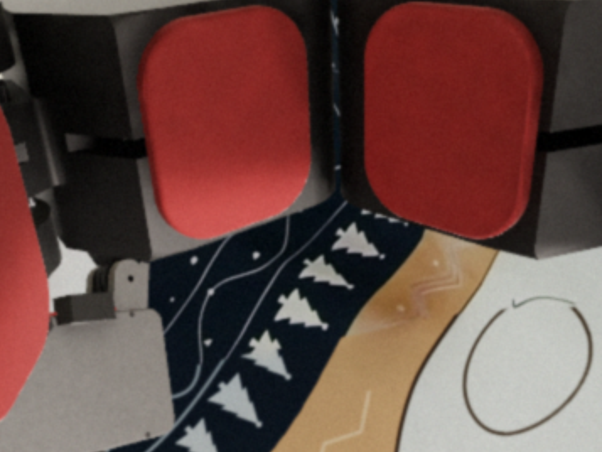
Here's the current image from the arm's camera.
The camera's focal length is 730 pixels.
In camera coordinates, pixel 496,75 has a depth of 0.11 meters.
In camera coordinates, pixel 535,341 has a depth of 0.79 meters.
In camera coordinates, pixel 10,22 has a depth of 0.11 meters.
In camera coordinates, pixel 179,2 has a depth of 0.11 meters.
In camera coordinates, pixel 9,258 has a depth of 0.08 meters.
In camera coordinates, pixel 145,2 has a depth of 0.11 meters.
